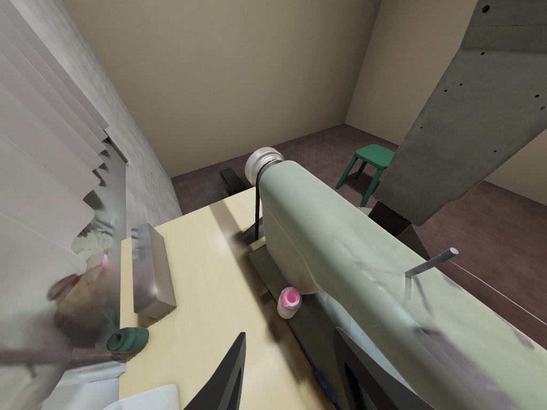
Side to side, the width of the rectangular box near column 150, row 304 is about 0.072 m.
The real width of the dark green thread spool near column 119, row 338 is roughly 0.039 m.
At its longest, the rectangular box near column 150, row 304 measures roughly 0.191 m.
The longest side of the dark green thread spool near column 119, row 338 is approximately 0.059 m.
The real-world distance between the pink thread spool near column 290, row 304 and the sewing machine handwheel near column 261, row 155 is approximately 0.240 m.
